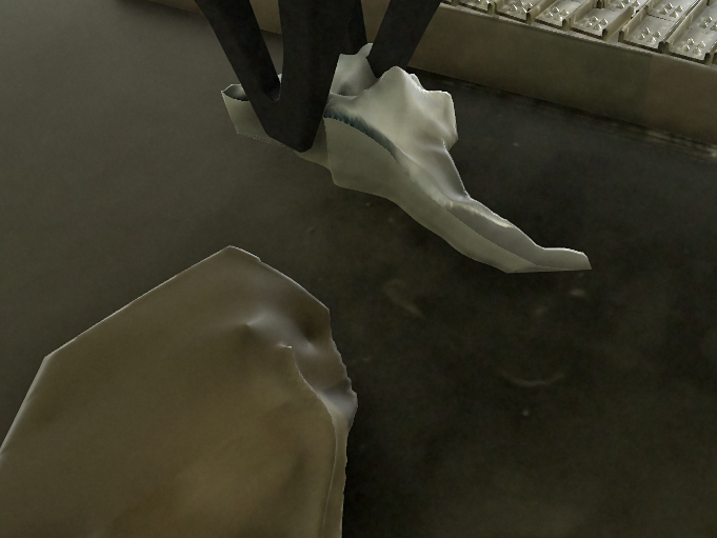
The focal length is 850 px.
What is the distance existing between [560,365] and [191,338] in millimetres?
84

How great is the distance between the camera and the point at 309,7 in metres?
0.178

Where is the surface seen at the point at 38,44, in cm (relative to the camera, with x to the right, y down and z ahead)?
(-11.6, -8.1, 32.7)

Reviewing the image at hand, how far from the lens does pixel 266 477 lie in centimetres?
15.0

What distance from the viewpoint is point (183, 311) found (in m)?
0.184

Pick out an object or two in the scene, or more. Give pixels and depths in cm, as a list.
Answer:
- off-white crumpled scrap (386, 158): 20.8 cm

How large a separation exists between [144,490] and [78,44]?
214 mm

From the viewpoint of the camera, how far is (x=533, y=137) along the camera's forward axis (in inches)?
10.27

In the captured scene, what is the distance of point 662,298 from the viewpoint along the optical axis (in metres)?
0.208

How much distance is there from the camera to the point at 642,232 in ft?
0.742

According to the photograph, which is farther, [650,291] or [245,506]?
[650,291]

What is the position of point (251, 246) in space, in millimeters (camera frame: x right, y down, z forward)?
(-29, -6, 237)

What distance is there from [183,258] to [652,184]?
13.3 centimetres

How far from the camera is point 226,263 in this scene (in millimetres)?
198

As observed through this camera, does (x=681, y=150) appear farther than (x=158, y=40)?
No

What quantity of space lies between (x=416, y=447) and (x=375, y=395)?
0.058 feet

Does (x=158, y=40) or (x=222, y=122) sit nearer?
(x=222, y=122)

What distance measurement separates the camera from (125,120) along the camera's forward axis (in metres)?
0.286
